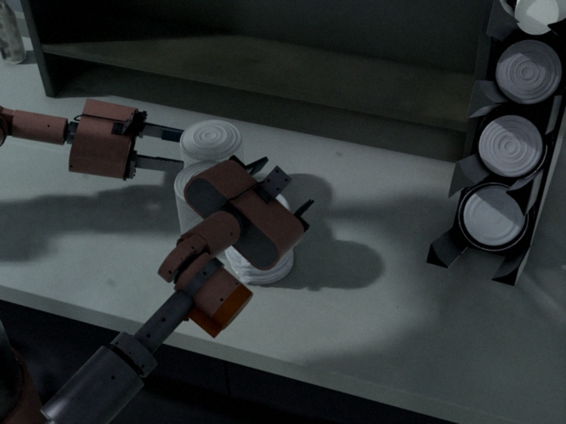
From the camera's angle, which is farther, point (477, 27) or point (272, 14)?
point (272, 14)

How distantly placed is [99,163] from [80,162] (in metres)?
0.029

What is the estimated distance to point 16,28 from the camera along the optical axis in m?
1.768

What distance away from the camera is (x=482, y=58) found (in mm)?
1354

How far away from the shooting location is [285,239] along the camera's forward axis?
44.51 inches

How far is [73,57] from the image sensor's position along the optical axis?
1.694 m

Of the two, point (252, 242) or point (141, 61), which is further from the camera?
point (141, 61)

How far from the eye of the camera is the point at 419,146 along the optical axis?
5.116 feet

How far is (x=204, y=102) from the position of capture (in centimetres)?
166.0

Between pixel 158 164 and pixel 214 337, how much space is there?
50.6 centimetres

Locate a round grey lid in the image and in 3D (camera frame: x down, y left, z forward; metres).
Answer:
[497, 211], at (-0.001, -0.315, 1.358)

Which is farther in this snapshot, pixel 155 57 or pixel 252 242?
pixel 155 57

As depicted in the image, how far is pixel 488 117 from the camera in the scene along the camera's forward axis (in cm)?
137.5

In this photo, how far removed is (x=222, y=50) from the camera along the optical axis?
160.7 cm

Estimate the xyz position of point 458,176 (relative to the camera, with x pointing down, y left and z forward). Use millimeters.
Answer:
(-47, -231, 1219)

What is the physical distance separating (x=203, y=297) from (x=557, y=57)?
26.35 inches

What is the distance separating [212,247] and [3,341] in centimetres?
35.2

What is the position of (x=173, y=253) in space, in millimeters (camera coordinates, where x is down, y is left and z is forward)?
(45, 117, 989)
